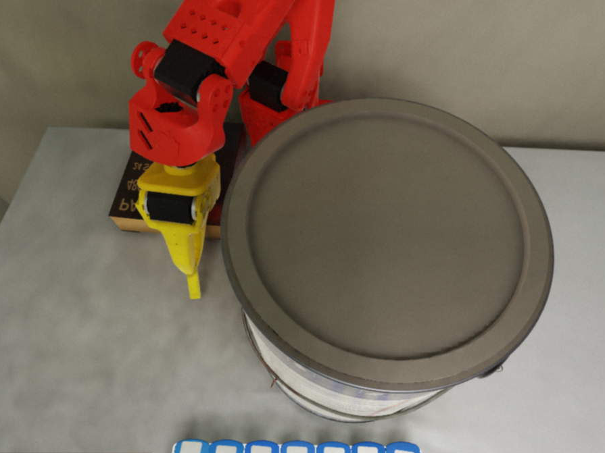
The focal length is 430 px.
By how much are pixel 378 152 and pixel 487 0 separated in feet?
0.969

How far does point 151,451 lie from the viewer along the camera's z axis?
0.341 m

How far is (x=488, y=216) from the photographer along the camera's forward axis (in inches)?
8.90

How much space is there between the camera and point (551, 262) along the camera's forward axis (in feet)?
0.693

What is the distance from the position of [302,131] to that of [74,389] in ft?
0.960

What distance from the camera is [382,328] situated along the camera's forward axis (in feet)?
0.650

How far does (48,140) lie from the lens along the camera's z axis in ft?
1.610

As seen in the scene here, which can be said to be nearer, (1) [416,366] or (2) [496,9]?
(1) [416,366]

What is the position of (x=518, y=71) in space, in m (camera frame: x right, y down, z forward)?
(0.253, -0.182, 0.502)

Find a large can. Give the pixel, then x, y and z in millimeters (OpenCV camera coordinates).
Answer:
(299, 372), at (-2, 75, 219)

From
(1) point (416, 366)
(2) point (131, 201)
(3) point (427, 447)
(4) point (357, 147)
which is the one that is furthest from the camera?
(2) point (131, 201)

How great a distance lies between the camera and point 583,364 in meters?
0.372

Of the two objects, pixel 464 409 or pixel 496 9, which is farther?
pixel 496 9

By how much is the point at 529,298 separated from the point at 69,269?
1.288ft

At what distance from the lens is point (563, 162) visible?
0.476m

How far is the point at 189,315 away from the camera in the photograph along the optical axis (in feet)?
1.296

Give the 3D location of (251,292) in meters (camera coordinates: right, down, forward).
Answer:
(-0.024, 0.031, 0.202)

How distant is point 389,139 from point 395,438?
9.59 inches
